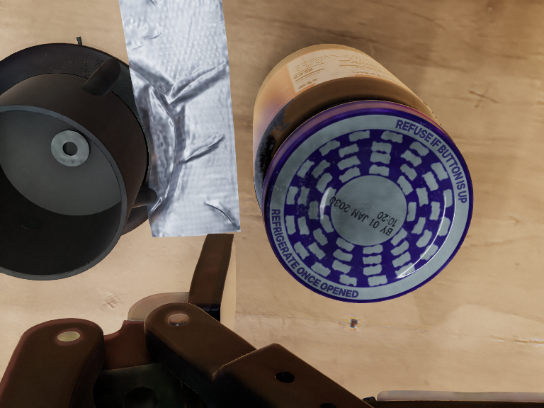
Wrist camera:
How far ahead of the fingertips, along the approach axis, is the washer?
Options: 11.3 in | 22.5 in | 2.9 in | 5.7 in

5.7 in

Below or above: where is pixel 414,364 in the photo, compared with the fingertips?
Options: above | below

below

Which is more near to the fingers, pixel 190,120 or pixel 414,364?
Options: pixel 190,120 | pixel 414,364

pixel 190,120

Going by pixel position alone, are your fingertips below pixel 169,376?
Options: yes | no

no

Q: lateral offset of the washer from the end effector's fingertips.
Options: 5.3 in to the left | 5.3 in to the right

5.3 in to the left

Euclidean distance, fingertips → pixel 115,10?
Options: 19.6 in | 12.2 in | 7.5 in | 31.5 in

7.5 in

